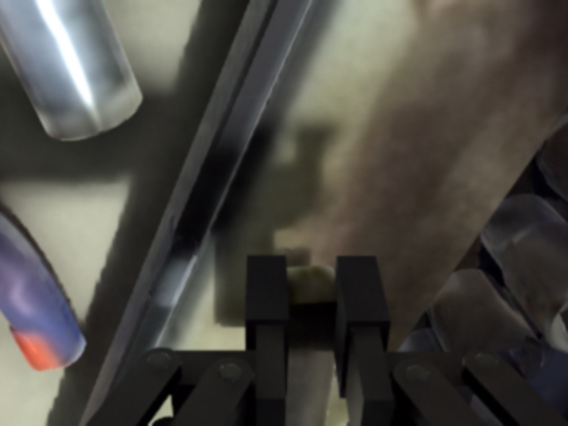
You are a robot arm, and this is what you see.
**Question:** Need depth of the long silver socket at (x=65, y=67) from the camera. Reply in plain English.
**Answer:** It's 120 millimetres away.

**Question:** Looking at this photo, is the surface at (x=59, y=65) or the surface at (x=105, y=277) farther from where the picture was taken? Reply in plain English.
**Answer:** That's the surface at (x=105, y=277).

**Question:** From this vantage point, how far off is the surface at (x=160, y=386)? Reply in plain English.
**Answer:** 92 millimetres, roughly.

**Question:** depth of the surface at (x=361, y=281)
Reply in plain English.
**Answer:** That's 112 millimetres.

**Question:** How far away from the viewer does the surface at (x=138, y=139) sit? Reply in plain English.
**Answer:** The camera is 154 millimetres from the surface at (x=138, y=139).

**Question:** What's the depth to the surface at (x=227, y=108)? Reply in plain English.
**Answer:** Looks like 125 millimetres.

